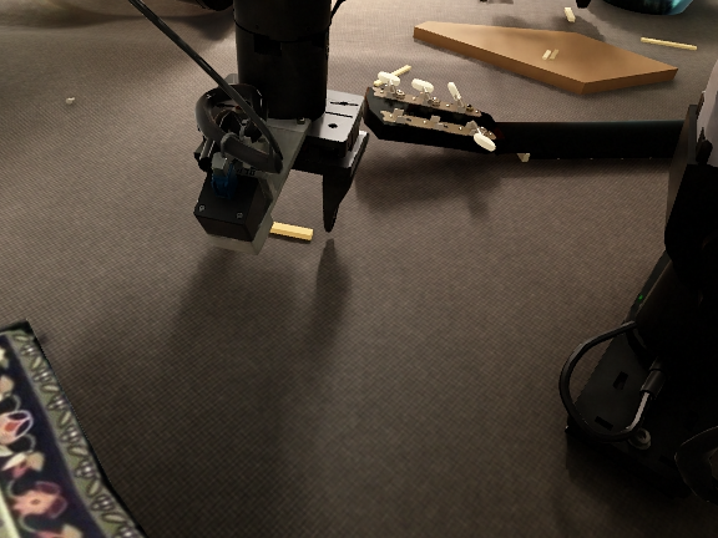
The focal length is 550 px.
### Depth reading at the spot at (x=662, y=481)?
Somewhere near 11 inches.

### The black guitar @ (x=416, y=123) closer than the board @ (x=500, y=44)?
yes

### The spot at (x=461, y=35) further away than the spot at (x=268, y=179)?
yes

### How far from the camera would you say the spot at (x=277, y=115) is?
It's about 13 inches away.

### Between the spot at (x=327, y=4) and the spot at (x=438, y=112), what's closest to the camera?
Closer: the spot at (x=327, y=4)

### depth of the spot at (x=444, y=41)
Its depth is about 28 inches.

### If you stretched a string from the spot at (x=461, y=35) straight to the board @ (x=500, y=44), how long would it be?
They're about 2 inches apart.

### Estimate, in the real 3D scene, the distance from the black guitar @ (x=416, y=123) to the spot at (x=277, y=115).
approx 7 inches

